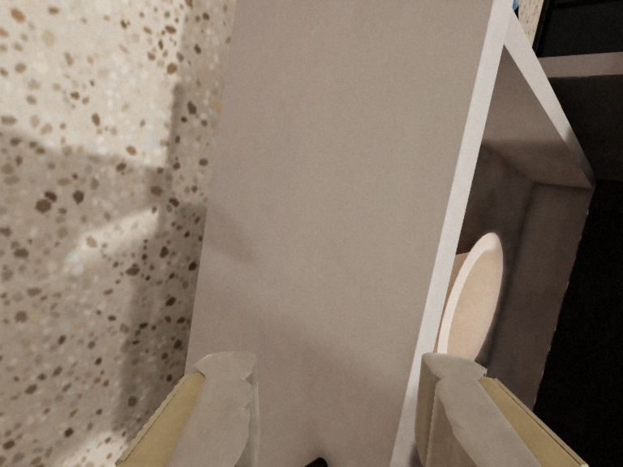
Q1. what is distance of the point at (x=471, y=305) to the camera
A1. Somewhere near 15.5 inches.

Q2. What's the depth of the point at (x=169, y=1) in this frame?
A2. 10.1 inches.

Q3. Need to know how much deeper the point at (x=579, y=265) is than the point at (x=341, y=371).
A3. 22.7 inches.

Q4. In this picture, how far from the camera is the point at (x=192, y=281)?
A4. 12.6 inches.

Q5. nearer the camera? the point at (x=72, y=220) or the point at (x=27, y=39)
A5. The point at (x=27, y=39).

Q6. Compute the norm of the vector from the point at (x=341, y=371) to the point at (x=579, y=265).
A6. Approximately 30.3 inches.

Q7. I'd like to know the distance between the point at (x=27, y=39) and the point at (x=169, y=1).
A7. About 3.7 inches apart.

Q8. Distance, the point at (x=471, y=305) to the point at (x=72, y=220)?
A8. It comes to 14.4 inches.

